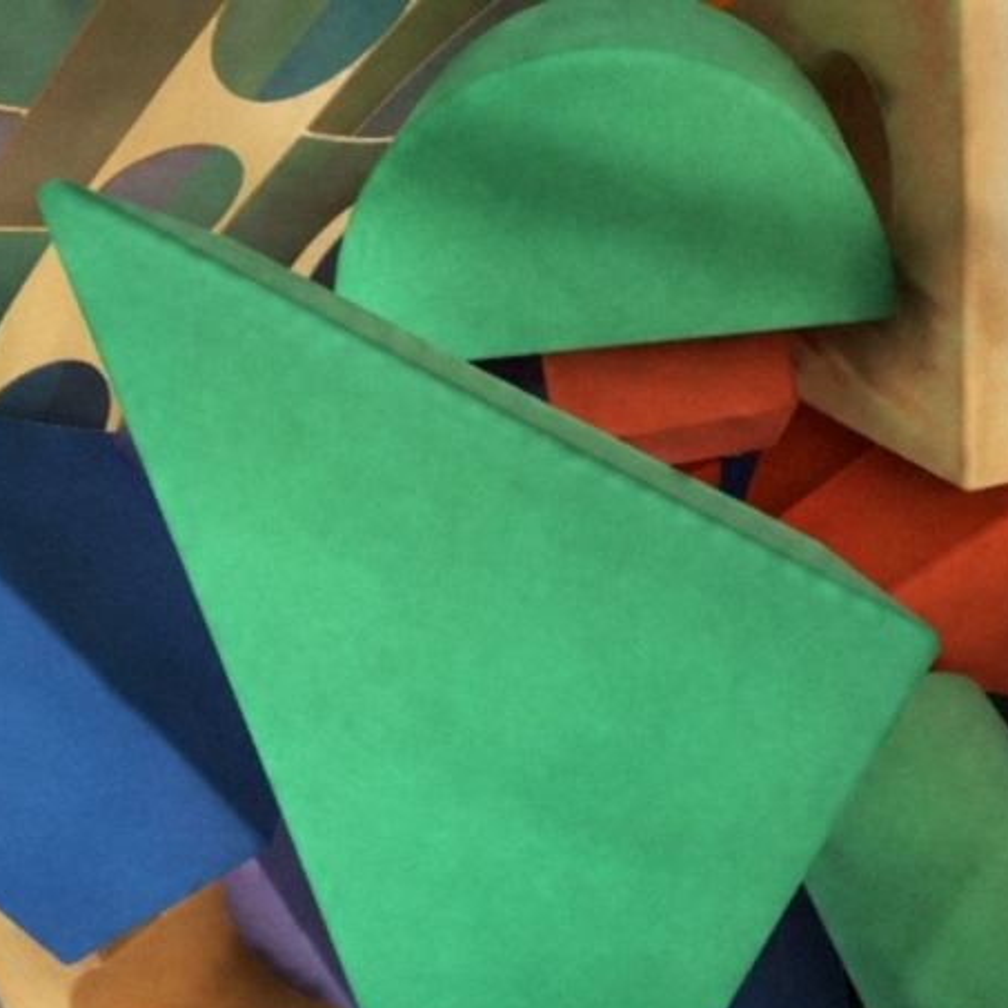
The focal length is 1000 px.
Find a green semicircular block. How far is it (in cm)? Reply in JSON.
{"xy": [746, 228], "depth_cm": 13.2}
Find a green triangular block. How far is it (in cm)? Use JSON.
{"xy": [664, 682], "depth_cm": 7.5}
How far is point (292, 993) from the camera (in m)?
0.20
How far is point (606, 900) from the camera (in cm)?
7.9
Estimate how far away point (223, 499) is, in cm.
7.3
